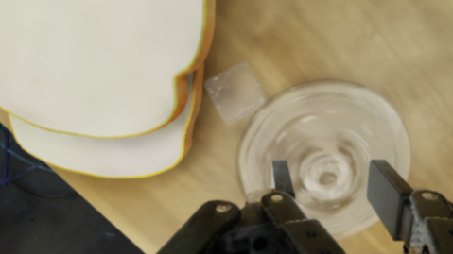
the spot at pixel column 430, row 72 lateral offset from jaws (cm)	right: 5.8
distance camera to the spot at pixel column 430, row 72 (cm)	18.4
the spot at pixel column 430, row 72 vert. offset from the gripper axis, wrist cam (cm)	up: 4.7
